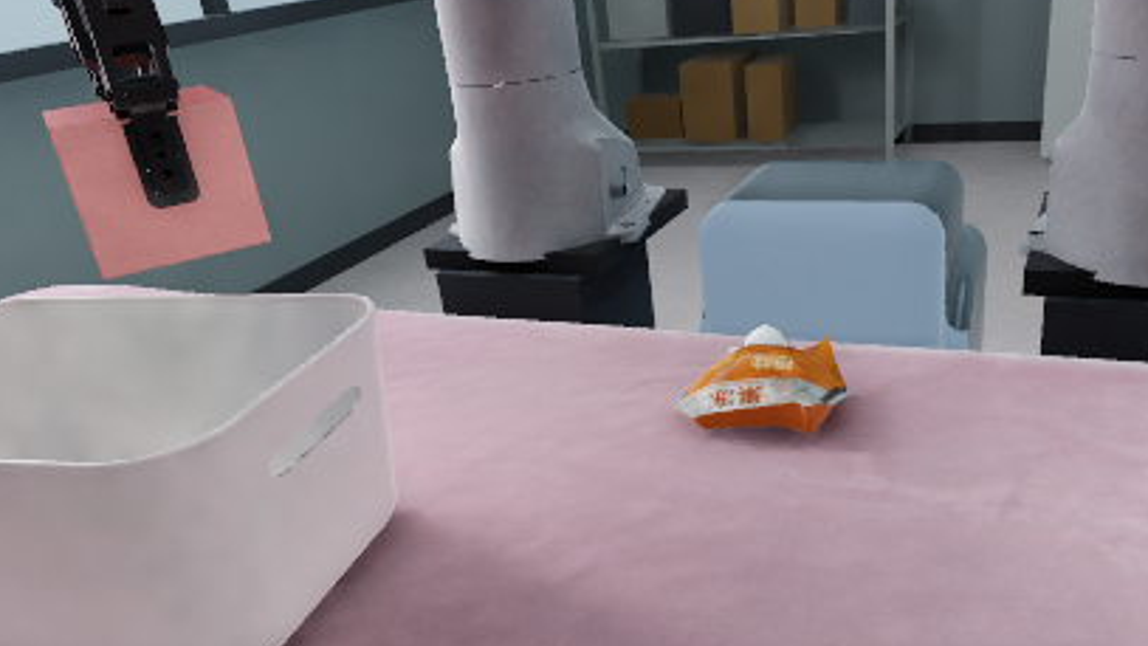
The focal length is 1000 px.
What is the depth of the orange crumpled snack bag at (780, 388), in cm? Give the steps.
Actual size ~ 9.3 cm
Endpoints: (680, 396), (845, 384)
Apparent size = sqrt((845 - 680)**2 + (396 - 384)**2) = 165 px
Distance = focal length * actual size / apparent size = 1000 * 9.3 / 165 = 56.4 cm
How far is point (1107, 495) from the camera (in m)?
0.47
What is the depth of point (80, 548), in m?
0.37
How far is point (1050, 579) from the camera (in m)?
0.41
